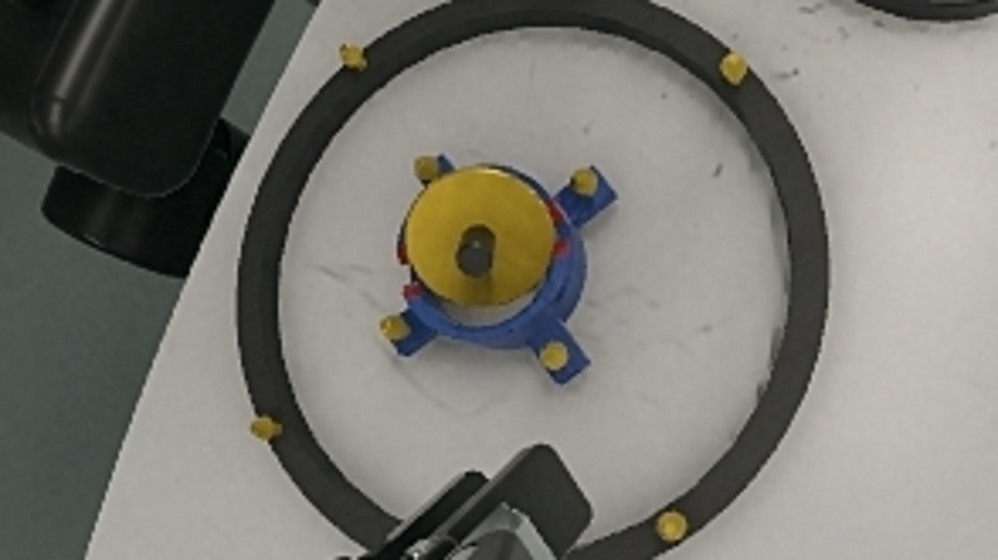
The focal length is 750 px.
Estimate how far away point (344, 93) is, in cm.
30.6
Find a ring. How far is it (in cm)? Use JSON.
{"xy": [751, 449], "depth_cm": 21.9}
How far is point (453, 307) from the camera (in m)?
0.261
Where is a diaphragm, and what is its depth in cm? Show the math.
Pixel: (446, 229)
Opposite edges: (403, 237), (552, 237)
Apparent span = 552 - 403 = 149 px
Actual span: about 4.9 cm
Distance = focal length * actual span / apparent span = 750 * 4.9 / 149 = 24.7 cm
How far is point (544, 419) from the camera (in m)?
0.257
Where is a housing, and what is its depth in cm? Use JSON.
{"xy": [534, 327], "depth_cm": 24.5}
